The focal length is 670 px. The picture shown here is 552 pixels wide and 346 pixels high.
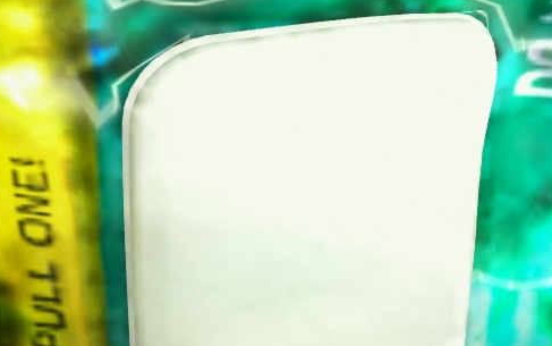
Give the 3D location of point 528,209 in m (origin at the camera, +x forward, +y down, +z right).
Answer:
(0.117, 0.006, 0.044)

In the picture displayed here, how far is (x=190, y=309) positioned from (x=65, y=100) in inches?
1.48

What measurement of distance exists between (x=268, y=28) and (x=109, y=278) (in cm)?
4.6

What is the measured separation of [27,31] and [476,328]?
0.088m

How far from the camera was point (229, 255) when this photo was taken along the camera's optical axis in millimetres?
105

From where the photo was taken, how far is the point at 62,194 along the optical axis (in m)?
0.100

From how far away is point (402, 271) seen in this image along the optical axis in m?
0.112

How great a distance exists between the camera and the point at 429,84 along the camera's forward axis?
0.106m

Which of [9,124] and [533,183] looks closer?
[9,124]

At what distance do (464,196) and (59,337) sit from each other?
0.230ft

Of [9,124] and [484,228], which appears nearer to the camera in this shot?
[9,124]

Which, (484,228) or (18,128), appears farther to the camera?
(484,228)

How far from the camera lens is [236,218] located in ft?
0.339

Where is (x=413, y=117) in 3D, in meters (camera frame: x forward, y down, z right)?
(0.106, -0.009, 0.022)

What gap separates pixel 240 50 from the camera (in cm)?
9.8

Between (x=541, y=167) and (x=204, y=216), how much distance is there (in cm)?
5.9

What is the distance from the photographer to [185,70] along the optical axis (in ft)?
0.313

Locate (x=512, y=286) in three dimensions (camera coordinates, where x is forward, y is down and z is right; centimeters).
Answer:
(11.8, 2.0, 4.1)

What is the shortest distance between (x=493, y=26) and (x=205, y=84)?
0.049m

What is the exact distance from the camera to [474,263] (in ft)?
0.383

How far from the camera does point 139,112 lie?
96 mm
